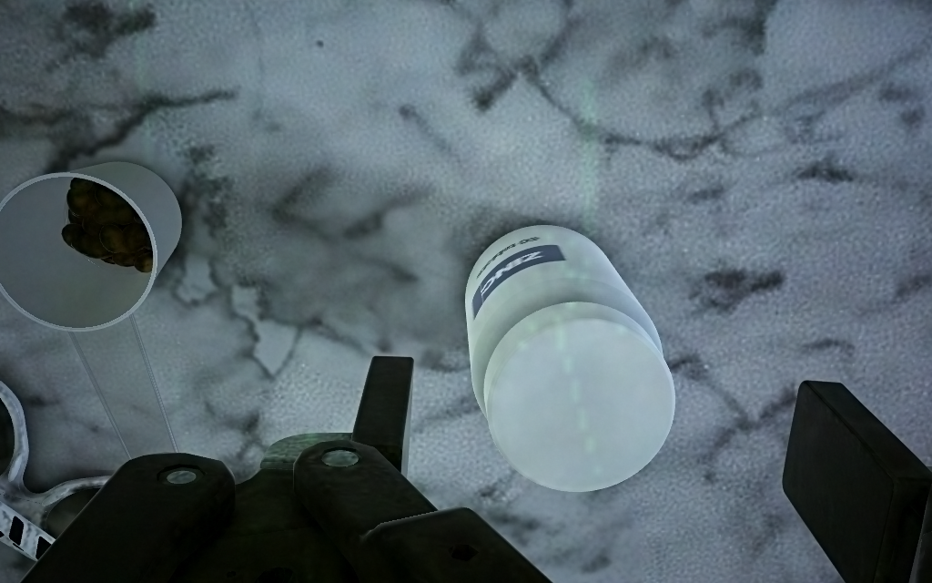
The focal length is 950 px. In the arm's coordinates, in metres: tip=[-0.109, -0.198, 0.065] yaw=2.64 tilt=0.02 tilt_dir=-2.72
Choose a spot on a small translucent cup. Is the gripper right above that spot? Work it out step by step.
Small translucent cup: at (66, 233)
Spot straight below the gripper: (545, 285)
Gap right in the image ≈ -0.146 m
Gap up in the image ≈ -0.010 m (as if seen from straight overhead; perspective puts the point's pixel above the landing spot)
Image right, in the arm's axes = (cos(yaw), sin(yaw)) = (cos(2.64), sin(2.64)) = (-0.877, 0.481)
Image up, in the arm's axes = (-sin(yaw), cos(yaw)) = (-0.481, -0.877)
Move = gap right × image right + gap up × image up = -0.146 × (-0.877, 0.481) + (-0.010) × (-0.481, -0.877) = (0.133, -0.061) m
Target = tip + move = (-0.109, -0.198) + (0.133, -0.061) = (0.024, -0.259) m
Length of the move = √(0.133² + (-0.061)²) = 0.146 m
Lined up (within 0.02 m)? 0.146 ≥ 0.02, so no
